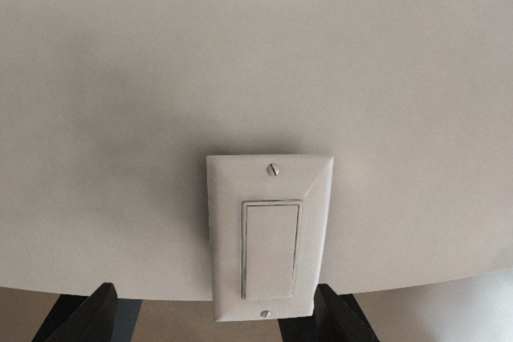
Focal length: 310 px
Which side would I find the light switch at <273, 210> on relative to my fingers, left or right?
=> right
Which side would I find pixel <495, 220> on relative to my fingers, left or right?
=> right
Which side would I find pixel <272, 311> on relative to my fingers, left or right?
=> right
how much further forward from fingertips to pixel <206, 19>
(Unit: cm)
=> 11.0
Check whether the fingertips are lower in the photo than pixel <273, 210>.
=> yes
